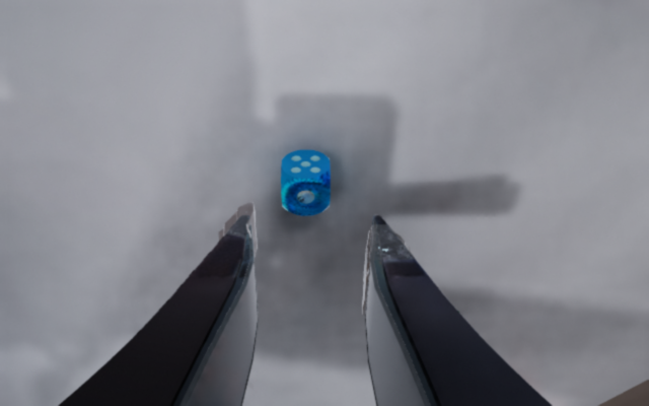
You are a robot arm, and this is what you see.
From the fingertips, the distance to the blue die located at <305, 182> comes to 14 mm.
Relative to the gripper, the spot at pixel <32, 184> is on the left.
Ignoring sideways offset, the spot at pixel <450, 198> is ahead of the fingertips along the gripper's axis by 27 mm.
